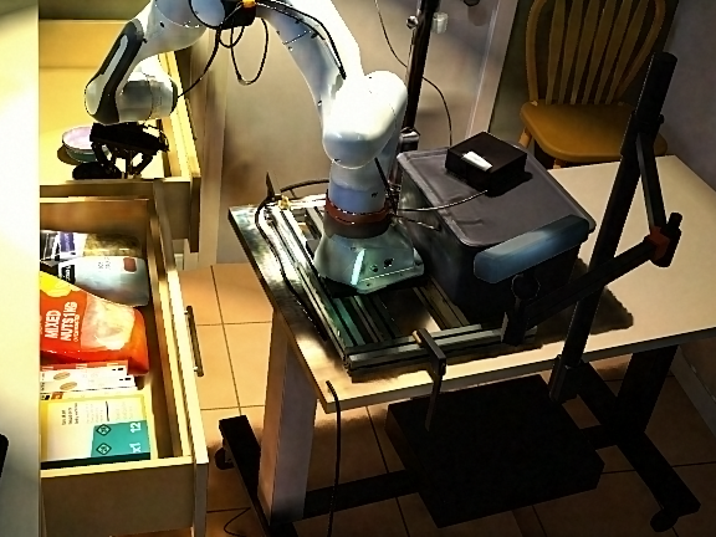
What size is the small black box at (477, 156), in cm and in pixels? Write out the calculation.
Physical span: about 13.7 cm
Endpoints: (455, 145), (515, 176)
Apparent span = sqrt((515 - 455)^2 + (176 - 145)^2) = 68 px
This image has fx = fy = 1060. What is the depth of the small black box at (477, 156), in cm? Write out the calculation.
Distance = focal length * physical span / apparent span = 1060 * 13.7 / 68 = 213.6 cm
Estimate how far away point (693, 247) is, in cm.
242.9
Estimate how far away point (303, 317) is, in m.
2.056
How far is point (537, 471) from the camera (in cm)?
258.3
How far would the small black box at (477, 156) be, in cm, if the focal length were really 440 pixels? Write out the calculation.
Distance = focal length * physical span / apparent span = 440 * 13.7 / 68 = 88.6 cm
